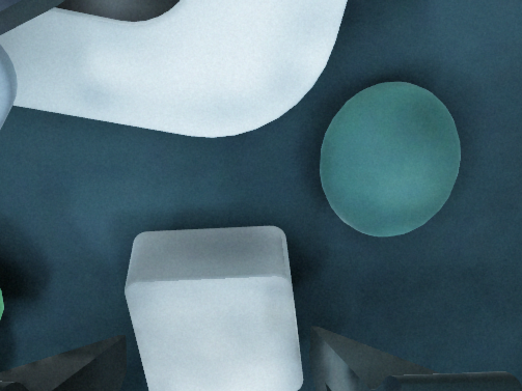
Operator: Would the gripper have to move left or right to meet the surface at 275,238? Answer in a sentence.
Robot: I'd say right.
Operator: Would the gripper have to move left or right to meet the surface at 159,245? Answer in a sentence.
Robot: I'd say left.
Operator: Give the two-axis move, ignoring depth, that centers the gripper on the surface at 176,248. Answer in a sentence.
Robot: Shift it 0.4 inches to the left and 1.0 inches up.
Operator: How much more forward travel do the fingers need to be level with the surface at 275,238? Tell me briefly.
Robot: 0.3 inches in the pointing direction.
